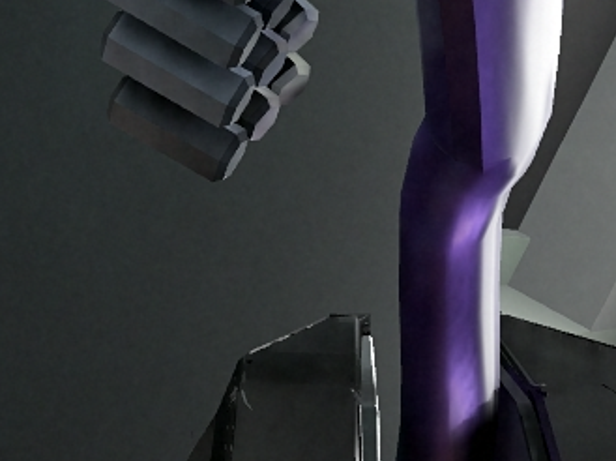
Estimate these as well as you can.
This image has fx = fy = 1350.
How much farther the surface at x=596, y=53 is than the surface at x=139, y=175 from the camera: 1659 millimetres.
How much farther the surface at x=611, y=165 is than the surface at x=173, y=186 from the camera: 1686 millimetres.
How much farther the surface at x=92, y=203 is than the surface at x=375, y=443 from the camera: 206 millimetres.
The straight-line distance between the surface at x=611, y=165 and the surface at x=596, y=53 is 168 millimetres.
Along the camera's viewing axis, the surface at x=266, y=298 is 357 millimetres out.
Taking depth into account, the surface at x=92, y=203 and the surface at x=173, y=186 are 31 millimetres apart.
